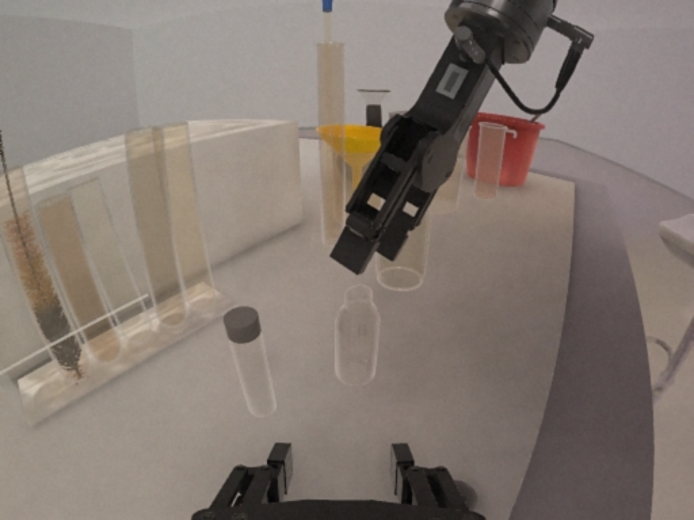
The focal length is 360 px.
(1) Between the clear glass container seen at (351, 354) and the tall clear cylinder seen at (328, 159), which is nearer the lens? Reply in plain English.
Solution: From the camera's viewpoint, the closer of the tall clear cylinder seen at (328, 159) and the clear glass container seen at (351, 354) is the clear glass container.
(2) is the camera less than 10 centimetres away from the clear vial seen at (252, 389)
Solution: no
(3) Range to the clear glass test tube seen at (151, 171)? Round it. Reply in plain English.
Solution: The camera is separated from the clear glass test tube seen at (151, 171) by 23 centimetres.
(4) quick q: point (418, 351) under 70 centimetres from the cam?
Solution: yes
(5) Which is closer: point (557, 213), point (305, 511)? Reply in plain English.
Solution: Between point (557, 213) and point (305, 511), the lens is nearest to point (305, 511).
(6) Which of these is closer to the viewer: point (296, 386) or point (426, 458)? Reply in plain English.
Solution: Looking at point (296, 386) and point (426, 458), what sits nearer the lens is point (426, 458).
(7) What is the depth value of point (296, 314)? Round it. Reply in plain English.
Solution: The z-distance from the camera to point (296, 314) is 33 centimetres.
